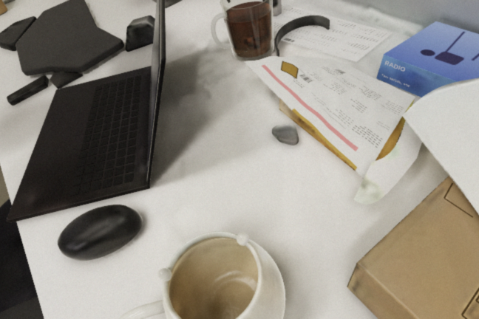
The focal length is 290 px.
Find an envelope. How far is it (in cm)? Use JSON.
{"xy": [356, 136], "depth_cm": 39.4}
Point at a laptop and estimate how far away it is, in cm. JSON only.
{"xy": [72, 145], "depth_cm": 52.1}
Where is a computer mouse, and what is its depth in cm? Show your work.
Position in the image: (97, 235)
Edge pixels: (89, 210), (110, 253)
Apparent size = sqrt((110 - 89)**2 + (253 - 210)**2) = 48 px
Real size ~ 6.4 cm
Distance = focal length * real size / apparent size = 290 * 6.4 / 48 = 38.7 cm
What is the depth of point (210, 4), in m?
0.805
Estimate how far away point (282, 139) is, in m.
0.446
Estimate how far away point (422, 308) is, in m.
0.225
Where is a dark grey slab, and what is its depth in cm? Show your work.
Position in the image: (78, 38)
Edge pixels: (20, 67), (95, 22)
Apparent size = sqrt((95 - 20)**2 + (67 - 22)**2) = 87 px
Real size ~ 22.7 cm
Distance = focal length * real size / apparent size = 290 * 22.7 / 87 = 75.7 cm
